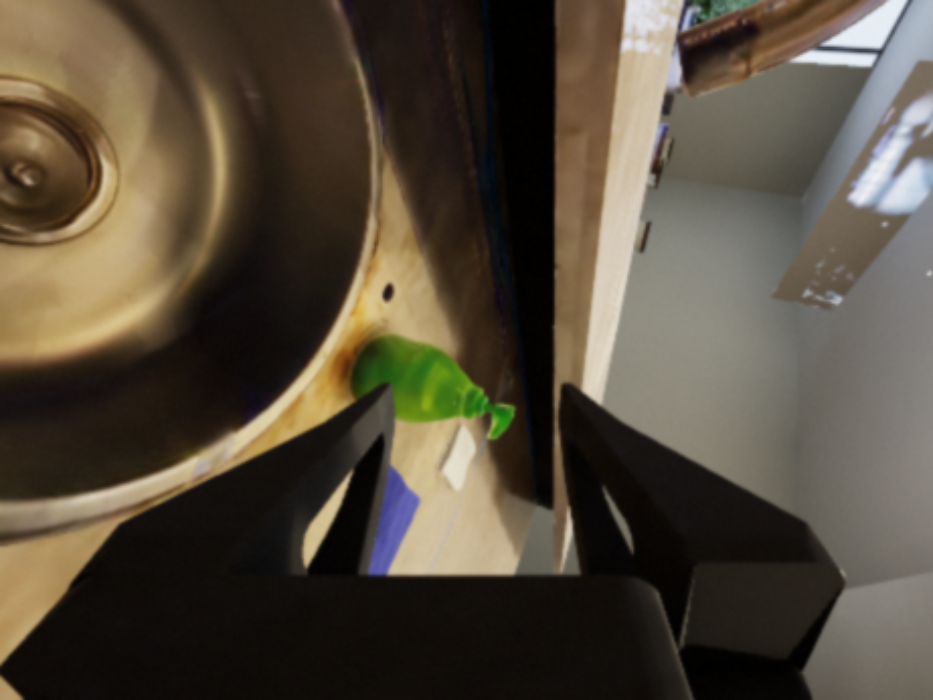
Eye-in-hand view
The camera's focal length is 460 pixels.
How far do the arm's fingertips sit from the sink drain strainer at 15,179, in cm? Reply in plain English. From the end effector fingertips to the sink drain strainer at 15,179 it is 38.0 cm.
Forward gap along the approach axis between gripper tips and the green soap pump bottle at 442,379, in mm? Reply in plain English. Only counting the approach direction, the green soap pump bottle at 442,379 is forward of the fingertip plane by 271 mm.
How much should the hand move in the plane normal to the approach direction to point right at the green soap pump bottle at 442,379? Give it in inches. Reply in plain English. To center the green soap pump bottle at 442,379 on the tool axis, the gripper moves 1.7 in to the left and 7.5 in down.
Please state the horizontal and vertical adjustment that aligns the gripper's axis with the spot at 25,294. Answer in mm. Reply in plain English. To center the spot at 25,294 on the tool axis, the gripper moves 332 mm to the left and 59 mm down.
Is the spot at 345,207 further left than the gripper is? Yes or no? Yes
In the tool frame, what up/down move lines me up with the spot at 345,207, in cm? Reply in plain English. The up/down offset of the spot at 345,207 from the tool axis, in the tool frame, is 3.1 cm down.
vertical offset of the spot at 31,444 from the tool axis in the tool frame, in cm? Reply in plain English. The up/down move of the end effector in its own frame that lines it up with the spot at 31,444 is 12.3 cm down.
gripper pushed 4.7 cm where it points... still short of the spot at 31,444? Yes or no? Yes
